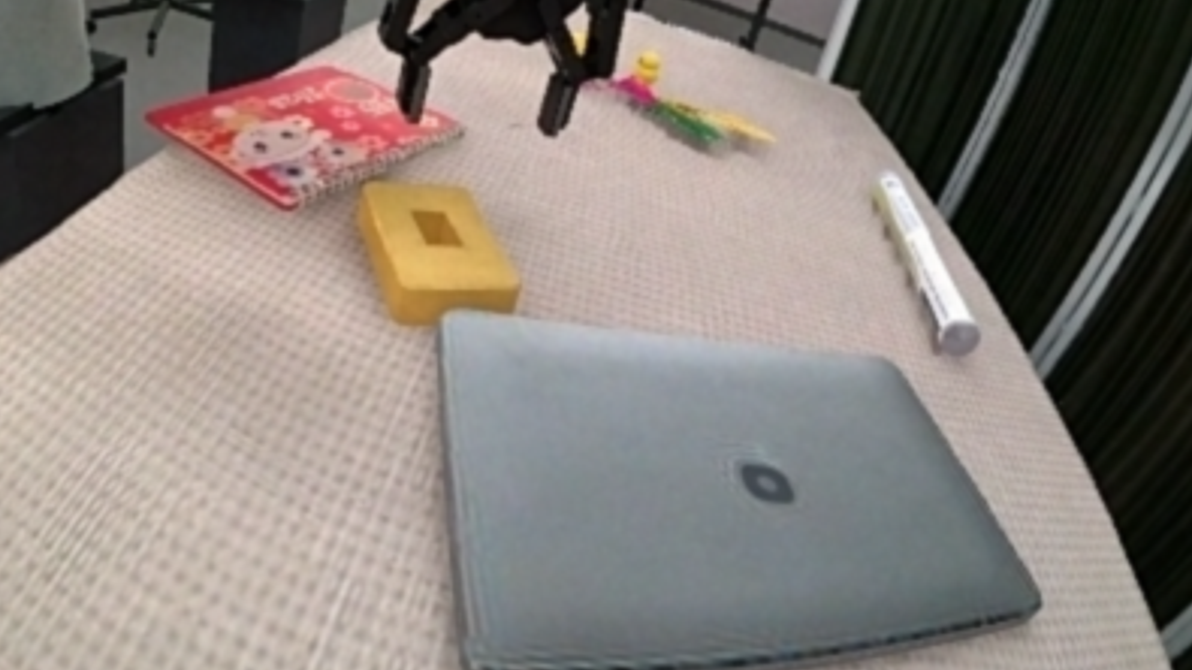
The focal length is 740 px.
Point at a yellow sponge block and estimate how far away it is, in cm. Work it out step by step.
Pixel: (454, 255)
Endpoints: (371, 258), (494, 238)
Size in the image = √((494 − 371)² + (258 − 238)²) = 125 px
True size ≈ 7.5 cm
Depth = focal length × true size / size in the image = 740 × 7.5 / 125 = 44.4 cm
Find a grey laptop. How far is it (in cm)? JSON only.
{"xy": [629, 559], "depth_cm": 28.8}
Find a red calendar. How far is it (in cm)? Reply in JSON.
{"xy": [327, 134], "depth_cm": 55.5}
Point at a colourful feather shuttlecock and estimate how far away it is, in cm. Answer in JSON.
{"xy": [680, 119], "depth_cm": 77.5}
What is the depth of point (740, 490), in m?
0.34
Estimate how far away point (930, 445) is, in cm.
40.1
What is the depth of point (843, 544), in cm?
31.9
